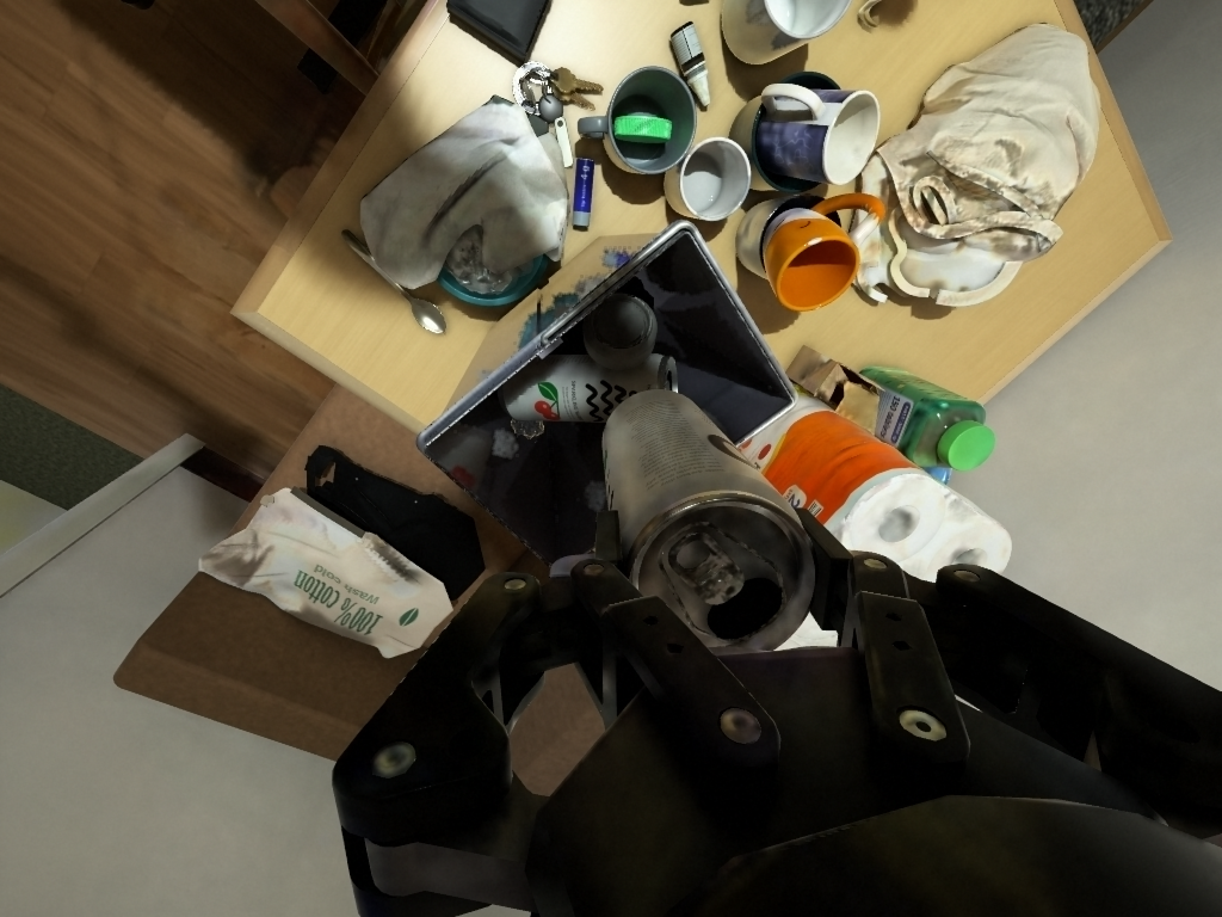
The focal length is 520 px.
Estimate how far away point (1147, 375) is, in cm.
67.7
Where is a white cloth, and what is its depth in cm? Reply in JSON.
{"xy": [492, 141], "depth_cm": 49.1}
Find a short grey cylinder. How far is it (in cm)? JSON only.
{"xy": [612, 321], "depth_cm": 39.3}
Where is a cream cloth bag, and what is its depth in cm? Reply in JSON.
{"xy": [1022, 161], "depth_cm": 52.6}
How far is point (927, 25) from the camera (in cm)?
57.4
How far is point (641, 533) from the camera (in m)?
0.14
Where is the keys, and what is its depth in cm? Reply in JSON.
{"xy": [563, 79], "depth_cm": 53.8}
